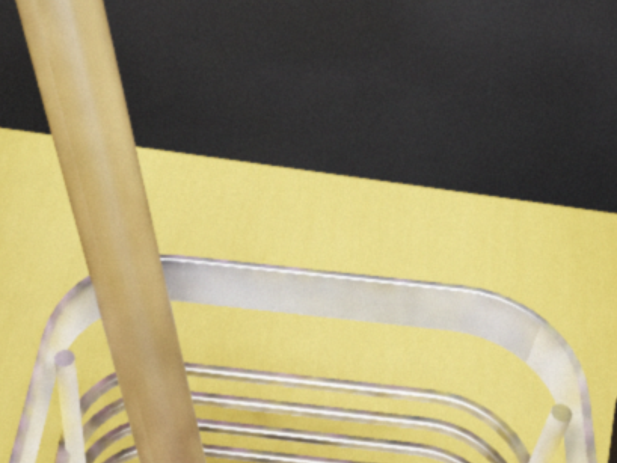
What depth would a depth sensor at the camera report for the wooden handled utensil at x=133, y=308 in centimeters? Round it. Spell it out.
Seventeen centimetres
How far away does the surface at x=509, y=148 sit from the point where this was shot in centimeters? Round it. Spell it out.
Fifty-seven centimetres
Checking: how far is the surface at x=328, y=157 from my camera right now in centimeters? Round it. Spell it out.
Fifty-seven centimetres
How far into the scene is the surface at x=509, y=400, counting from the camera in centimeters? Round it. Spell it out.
Twenty-nine centimetres
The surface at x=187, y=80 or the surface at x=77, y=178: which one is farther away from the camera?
The surface at x=187, y=80
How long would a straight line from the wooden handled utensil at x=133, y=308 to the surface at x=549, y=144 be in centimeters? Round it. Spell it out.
Forty-three centimetres
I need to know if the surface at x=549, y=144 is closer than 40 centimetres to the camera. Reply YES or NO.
NO
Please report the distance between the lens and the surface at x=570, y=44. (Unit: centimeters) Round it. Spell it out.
Fifty-two centimetres
